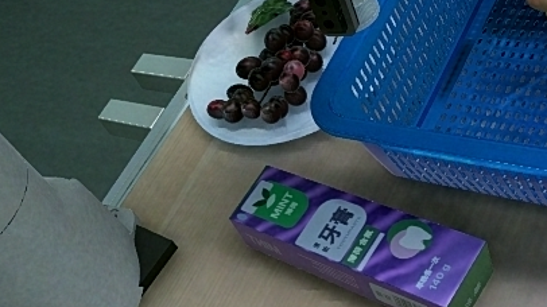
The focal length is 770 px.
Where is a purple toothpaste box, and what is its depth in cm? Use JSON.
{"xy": [383, 241], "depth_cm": 52.7}
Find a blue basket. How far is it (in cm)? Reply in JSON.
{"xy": [446, 150], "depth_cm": 47.0}
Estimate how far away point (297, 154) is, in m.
0.659
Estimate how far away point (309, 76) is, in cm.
70.6
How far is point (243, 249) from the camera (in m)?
0.622
